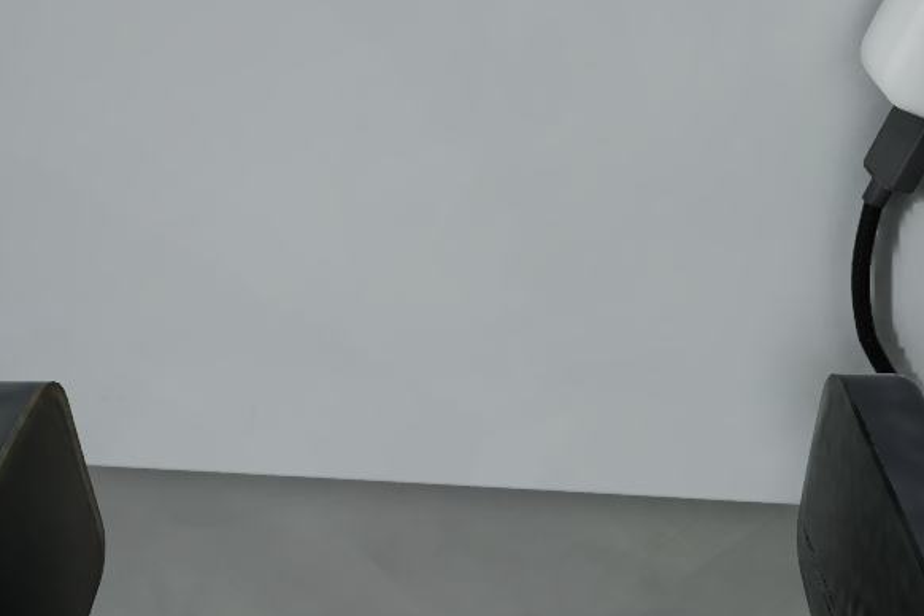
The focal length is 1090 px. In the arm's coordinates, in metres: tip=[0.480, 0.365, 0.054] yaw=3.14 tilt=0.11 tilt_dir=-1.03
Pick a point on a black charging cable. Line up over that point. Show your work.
Black charging cable: at (861, 305)
Spot straight below the gripper: (515, 35)
Gap right in the picture ≈ 0.077 m
Gap up in the picture ≈ -0.055 m
Picture right, in the arm's axes = (cos(yaw), sin(yaw)) = (cos(3.14), sin(3.14)) = (-1.000, 0.002)
Picture up, in the arm's axes = (-sin(yaw), cos(yaw)) = (-0.002, -1.000)
Move = gap right × picture right + gap up × picture up = 0.077 × (-1.000, 0.002) + (-0.055) × (-0.002, -1.000) = (-0.077, 0.055) m
Target = tip + move = (0.480, 0.365) + (-0.077, 0.055) = (0.403, 0.420) m
Length of the move = √((-0.077)² + 0.055²) = 0.095 m
Lined up before the move (within 0.02 m)? 0.095 ≥ 0.02, so no
